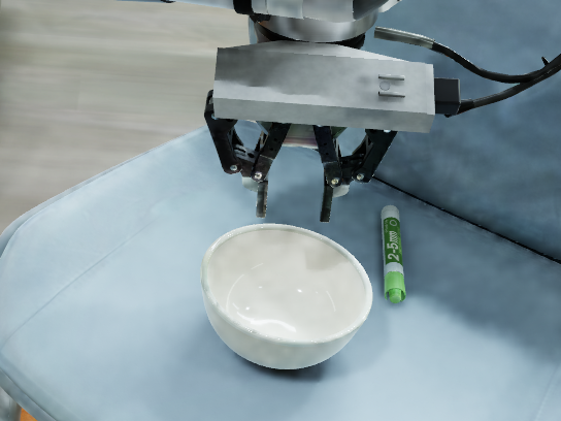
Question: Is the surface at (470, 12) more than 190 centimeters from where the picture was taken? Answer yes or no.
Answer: No

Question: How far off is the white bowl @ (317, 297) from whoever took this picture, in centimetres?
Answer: 79.4 centimeters

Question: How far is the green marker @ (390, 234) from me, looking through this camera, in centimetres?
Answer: 88.0 centimeters

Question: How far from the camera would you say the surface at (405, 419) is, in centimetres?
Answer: 72.5 centimeters

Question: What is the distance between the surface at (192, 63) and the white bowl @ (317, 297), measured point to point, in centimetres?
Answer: 151.4 centimeters

